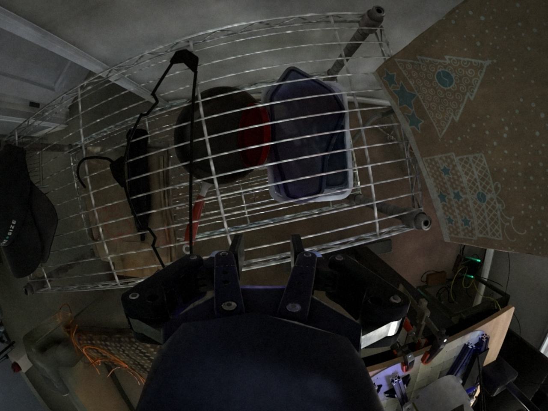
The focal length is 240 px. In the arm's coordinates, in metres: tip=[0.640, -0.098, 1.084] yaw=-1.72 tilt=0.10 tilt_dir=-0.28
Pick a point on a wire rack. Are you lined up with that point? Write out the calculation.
Wire rack: pixel (370, 17)
Where the gripper would land: (270, 179)
Offset right in the picture: about 0.176 m
Offset up in the picture: about 0.336 m
Picture right, in the arm's axes = (cos(yaw), sin(yaw)) = (cos(-1.72), sin(-1.72)) = (-0.149, -0.989)
Picture up, in the arm's axes = (-sin(yaw), cos(yaw)) = (0.989, -0.149)
Move = offset right * picture right + offset up * picture up = 0.176 * (-0.149, -0.989) + 0.336 * (0.989, -0.149) = (0.306, -0.224) m
Goal = tip + move = (0.640, -0.098) + (0.306, -0.224) = (0.946, -0.322) m
Distance to move = sqrt(0.306^2 + (-0.224)^2) = 0.379 m
Lined up (within 0.02 m)? 0.379 >= 0.02, so no
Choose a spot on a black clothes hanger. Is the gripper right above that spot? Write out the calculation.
Black clothes hanger: pixel (120, 176)
Where the gripper would land: (270, 179)
Offset right in the picture: about -0.240 m
Offset up in the picture: about 0.056 m
Picture right, in the arm's axes = (cos(yaw), sin(yaw)) = (cos(-1.72), sin(-1.72)) = (-0.149, -0.989)
Picture up, in the arm's axes = (-sin(yaw), cos(yaw)) = (0.989, -0.149)
Move = offset right * picture right + offset up * picture up = -0.240 * (-0.149, -0.989) + 0.056 * (0.989, -0.149) = (0.091, 0.229) m
Goal = tip + move = (0.640, -0.098) + (0.091, 0.229) = (0.731, 0.131) m
Distance to move = sqrt(0.091^2 + 0.229^2) = 0.246 m
Lined up (within 0.02 m)? 0.246 >= 0.02, so no
